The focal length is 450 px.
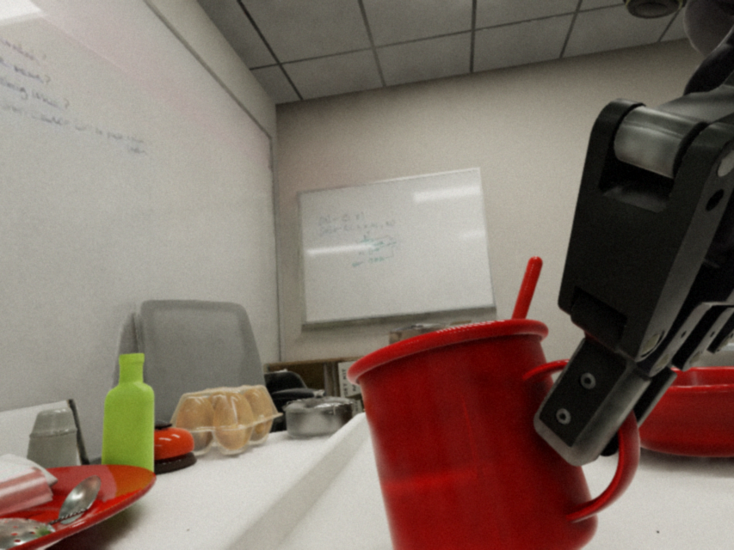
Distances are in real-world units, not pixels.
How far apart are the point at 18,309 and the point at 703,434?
1477mm

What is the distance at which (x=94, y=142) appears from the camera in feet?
5.095

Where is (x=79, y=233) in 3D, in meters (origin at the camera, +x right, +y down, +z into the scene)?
(-0.893, -0.130, 1.453)

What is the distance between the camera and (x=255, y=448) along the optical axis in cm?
54.5

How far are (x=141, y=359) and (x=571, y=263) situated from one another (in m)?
0.441

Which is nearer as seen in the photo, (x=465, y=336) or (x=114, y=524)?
(x=465, y=336)

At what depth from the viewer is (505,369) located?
6.34 inches

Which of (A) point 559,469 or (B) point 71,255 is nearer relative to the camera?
(A) point 559,469

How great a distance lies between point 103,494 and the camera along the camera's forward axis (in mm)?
344

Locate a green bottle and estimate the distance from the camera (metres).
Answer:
(126, 430), 0.424 metres

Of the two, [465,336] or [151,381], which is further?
[151,381]

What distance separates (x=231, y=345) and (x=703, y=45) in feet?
6.078

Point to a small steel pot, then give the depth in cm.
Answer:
(298,422), 58.2 cm

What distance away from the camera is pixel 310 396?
5.648 ft

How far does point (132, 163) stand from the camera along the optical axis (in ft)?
5.660

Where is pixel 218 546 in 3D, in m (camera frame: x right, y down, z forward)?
(-0.059, 0.109, 0.184)

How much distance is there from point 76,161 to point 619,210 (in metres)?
1.718

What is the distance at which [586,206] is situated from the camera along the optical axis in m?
0.100

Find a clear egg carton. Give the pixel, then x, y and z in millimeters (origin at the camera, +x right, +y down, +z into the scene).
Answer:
(240, 416), at (-140, 159, 511)

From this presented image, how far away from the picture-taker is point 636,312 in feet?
0.325
